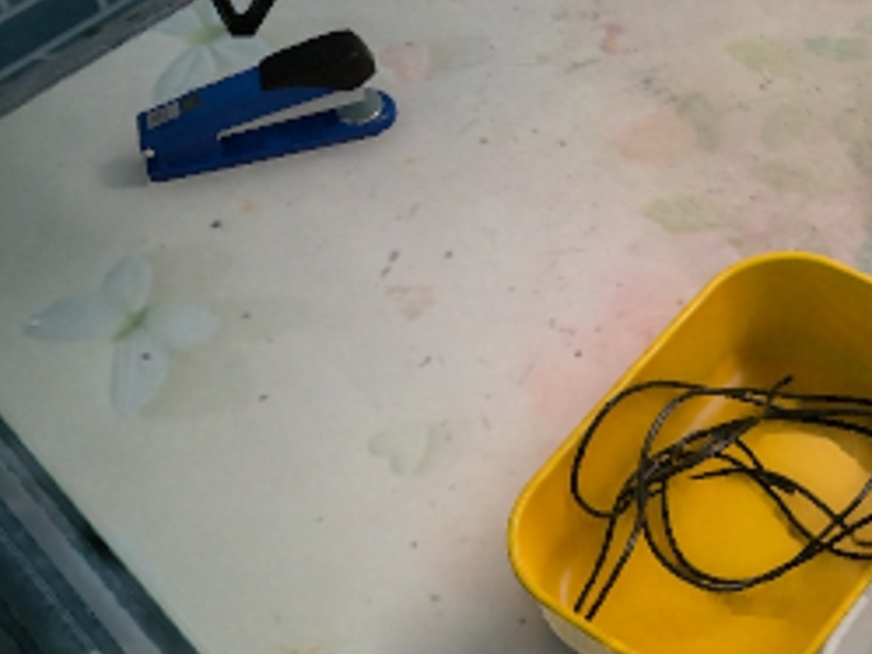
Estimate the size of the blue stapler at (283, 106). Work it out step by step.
Physical size ≈ 14.6 cm
Edge pixels: (142, 153), (374, 76)
Apparent size = √((374 − 142)² + (153 − 76)²) = 244 px
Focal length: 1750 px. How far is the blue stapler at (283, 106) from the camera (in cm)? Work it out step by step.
Depth = focal length × physical size ÷ apparent size = 1750 × 14.6 ÷ 244 = 104.7 cm
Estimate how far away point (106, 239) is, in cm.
103.3
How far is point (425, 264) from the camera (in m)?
1.002
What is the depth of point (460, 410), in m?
0.941
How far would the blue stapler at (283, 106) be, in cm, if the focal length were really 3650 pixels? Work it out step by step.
Depth = focal length × physical size ÷ apparent size = 3650 × 14.6 ÷ 244 = 218.4 cm
